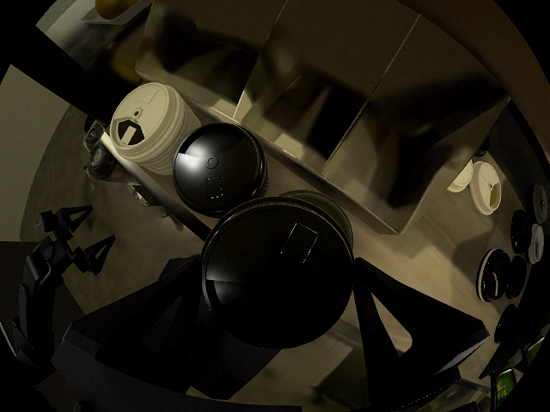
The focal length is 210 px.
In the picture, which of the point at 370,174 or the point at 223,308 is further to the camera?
the point at 370,174

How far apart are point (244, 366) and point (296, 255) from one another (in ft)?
3.045

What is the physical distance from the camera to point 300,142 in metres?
0.239

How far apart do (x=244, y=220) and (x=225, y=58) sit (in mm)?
291

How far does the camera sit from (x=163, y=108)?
6.46 inches

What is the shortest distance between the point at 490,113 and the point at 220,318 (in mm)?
262

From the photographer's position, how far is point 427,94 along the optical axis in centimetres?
14.8

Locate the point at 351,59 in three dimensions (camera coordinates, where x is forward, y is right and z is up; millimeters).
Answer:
(176, 83, 160)

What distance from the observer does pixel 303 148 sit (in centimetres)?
23.9

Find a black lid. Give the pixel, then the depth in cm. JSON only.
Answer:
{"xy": [275, 259], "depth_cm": 10.2}

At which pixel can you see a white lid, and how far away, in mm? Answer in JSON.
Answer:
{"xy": [143, 106], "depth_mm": 166}

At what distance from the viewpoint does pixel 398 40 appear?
11.8 centimetres

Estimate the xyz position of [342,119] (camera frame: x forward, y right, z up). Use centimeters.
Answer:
(24.1, 8.7, 11.1)

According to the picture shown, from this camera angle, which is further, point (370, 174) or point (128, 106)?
point (370, 174)

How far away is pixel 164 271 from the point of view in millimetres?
771

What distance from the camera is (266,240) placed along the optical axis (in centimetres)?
10.3

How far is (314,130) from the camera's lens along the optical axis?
24.1cm

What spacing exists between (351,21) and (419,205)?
0.190 meters

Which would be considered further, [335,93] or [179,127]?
[335,93]
